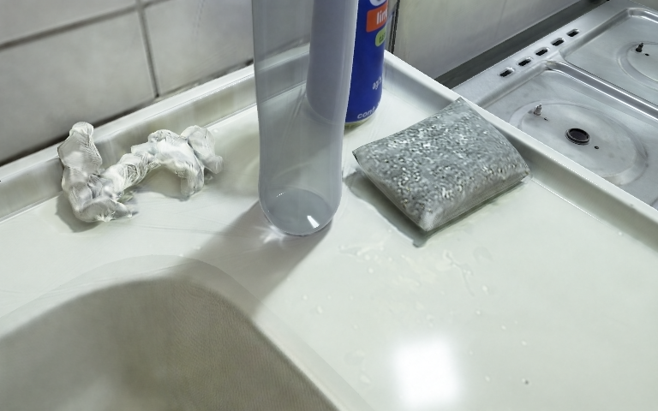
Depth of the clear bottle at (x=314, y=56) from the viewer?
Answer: about 29.5 centimetres
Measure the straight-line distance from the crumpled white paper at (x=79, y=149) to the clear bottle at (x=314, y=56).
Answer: about 19.5 centimetres
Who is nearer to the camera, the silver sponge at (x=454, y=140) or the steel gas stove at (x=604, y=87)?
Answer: the silver sponge
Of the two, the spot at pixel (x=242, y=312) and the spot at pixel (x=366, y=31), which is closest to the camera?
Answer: the spot at pixel (x=242, y=312)
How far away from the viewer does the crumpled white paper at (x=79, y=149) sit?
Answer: about 39.0 centimetres
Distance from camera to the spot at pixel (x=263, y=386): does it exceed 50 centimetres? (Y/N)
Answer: N
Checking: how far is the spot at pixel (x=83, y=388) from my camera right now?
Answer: about 38.2 centimetres
